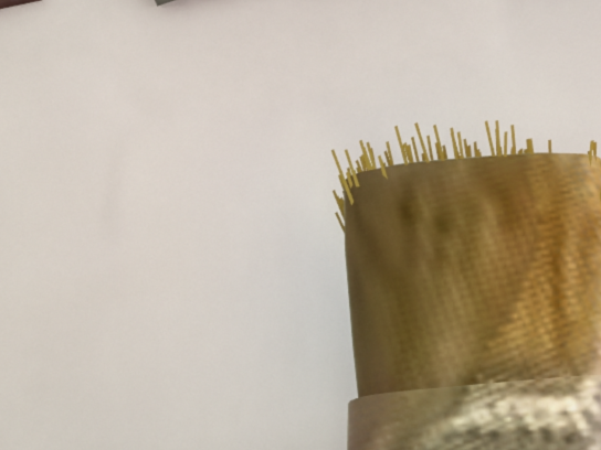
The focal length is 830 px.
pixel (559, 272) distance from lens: 9 centimeters
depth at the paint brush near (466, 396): 9 centimeters
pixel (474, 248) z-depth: 9 centimeters
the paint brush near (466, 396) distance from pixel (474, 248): 2 centimeters
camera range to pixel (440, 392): 9 centimeters
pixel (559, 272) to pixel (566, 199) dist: 1 centimeter
